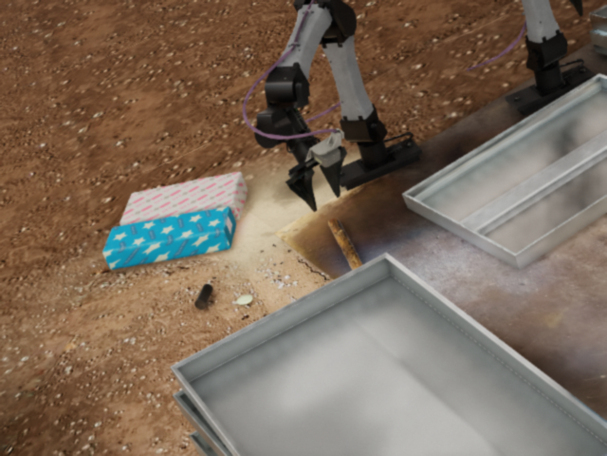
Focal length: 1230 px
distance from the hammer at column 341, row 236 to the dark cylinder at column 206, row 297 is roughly 1.1 ft
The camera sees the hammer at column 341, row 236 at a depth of 8.7 ft.
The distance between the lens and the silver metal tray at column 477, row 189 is 8.9 ft.
